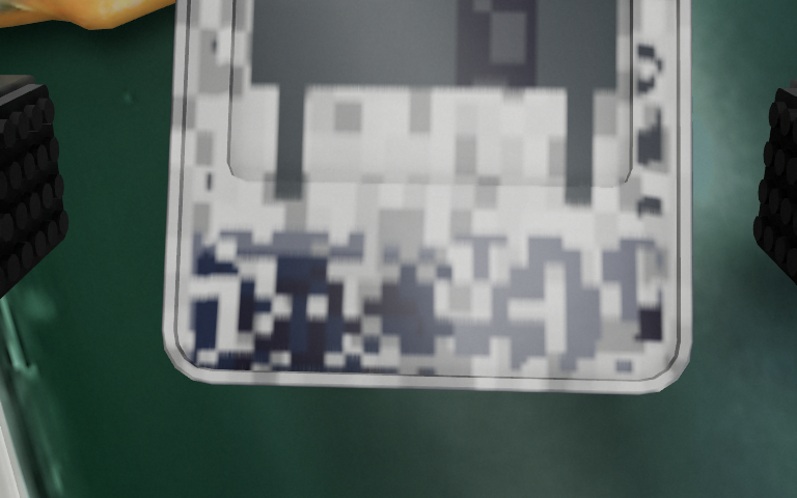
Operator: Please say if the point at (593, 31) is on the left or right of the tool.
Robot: Confirmed: right.
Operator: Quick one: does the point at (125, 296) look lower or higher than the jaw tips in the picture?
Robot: In the picture, the point at (125, 296) appears lower than the jaw tips.
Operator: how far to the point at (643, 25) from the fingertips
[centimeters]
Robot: My estimate: 4.2 centimeters.
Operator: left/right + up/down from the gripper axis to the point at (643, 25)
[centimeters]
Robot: It's 3.6 centimeters to the right and 1.3 centimeters up in the gripper's frame.
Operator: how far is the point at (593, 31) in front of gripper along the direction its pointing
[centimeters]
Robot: Still 2.1 centimeters.
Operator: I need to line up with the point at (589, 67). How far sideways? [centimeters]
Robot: 2.8 centimeters to the right.
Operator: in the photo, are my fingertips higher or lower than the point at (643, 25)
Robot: The fingertips are lower in the photo.
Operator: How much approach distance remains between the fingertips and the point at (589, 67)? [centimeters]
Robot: About 1.9 centimeters.
